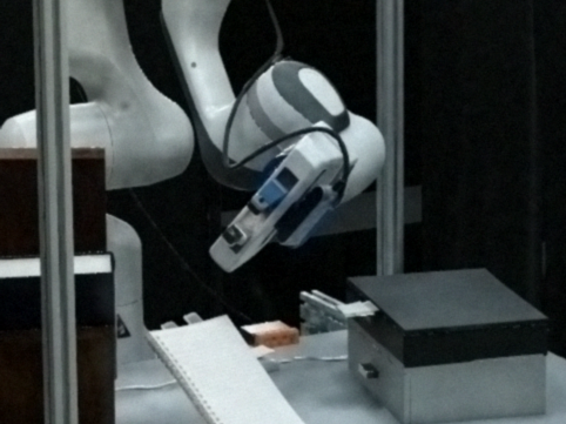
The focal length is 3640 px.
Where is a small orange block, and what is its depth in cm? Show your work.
Position in the image: (287, 335)
Edge pixels: (253, 341), (299, 335)
Span in the image = √((299 − 253)² + (341 − 335)²) = 46 px
Actual span ≈ 6.0 cm
Depth = focal length × actual span / span in the image = 3640 × 6.0 / 46 = 474.8 cm
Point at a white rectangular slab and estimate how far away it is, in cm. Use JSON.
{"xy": [197, 349], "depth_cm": 405.4}
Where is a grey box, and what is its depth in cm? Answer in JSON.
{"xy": [415, 350], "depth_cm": 416.8}
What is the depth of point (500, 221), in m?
5.059
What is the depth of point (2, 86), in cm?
525.0
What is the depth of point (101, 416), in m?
3.992
